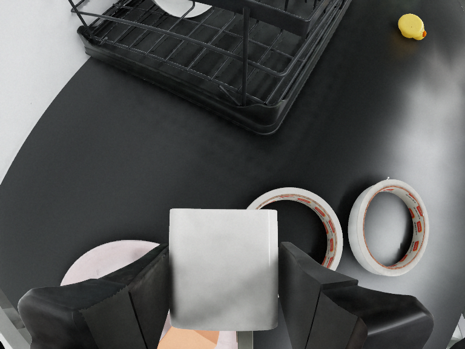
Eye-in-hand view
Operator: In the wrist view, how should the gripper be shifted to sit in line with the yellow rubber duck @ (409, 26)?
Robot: right: 293 millimetres, up: 248 millimetres
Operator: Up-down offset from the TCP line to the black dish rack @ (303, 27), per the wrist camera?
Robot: up: 117 millimetres
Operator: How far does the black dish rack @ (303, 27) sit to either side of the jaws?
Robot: right: 42 millimetres
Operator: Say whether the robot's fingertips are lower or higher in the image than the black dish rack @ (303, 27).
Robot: lower
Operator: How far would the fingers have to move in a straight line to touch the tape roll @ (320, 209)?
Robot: 118 millimetres
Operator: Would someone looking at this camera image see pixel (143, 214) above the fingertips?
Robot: yes
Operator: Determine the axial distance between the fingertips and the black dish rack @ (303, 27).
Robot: 27 millimetres
